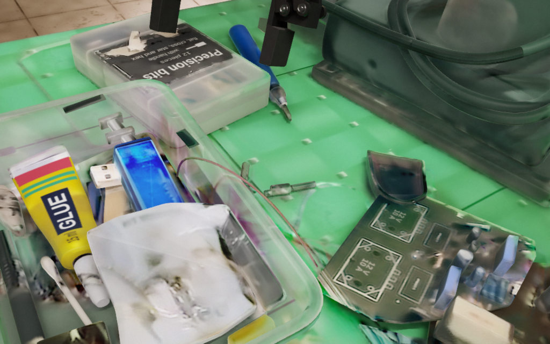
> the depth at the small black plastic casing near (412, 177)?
I'd say 314mm.
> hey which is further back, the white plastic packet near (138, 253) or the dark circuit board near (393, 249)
Looks like the dark circuit board.
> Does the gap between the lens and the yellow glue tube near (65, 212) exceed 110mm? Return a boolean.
True
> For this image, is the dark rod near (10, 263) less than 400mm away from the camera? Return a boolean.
True
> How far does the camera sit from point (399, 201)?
About 288mm from the camera.
